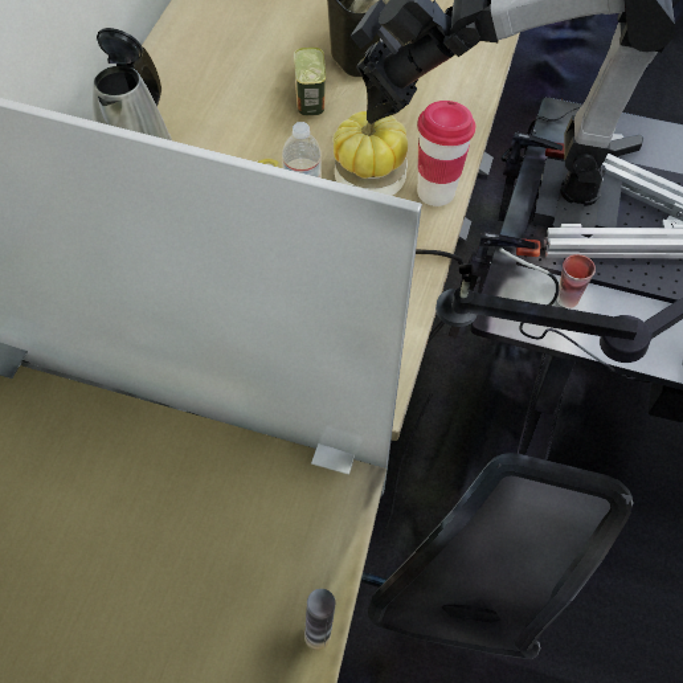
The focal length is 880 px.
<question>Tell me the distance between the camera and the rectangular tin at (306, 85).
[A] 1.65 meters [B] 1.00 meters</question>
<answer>[A]</answer>
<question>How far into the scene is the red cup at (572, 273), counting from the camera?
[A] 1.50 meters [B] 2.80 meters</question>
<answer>[A]</answer>
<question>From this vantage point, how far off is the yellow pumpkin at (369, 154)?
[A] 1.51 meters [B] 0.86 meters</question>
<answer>[A]</answer>
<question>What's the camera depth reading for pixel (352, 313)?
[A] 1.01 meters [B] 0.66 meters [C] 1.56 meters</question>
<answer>[A]</answer>
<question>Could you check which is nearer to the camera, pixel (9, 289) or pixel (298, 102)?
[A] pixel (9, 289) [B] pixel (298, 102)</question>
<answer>[A]</answer>
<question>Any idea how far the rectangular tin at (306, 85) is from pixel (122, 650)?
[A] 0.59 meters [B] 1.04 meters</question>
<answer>[B]</answer>
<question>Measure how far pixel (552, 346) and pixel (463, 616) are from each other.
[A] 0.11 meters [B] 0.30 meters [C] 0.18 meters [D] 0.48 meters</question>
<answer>[D]</answer>
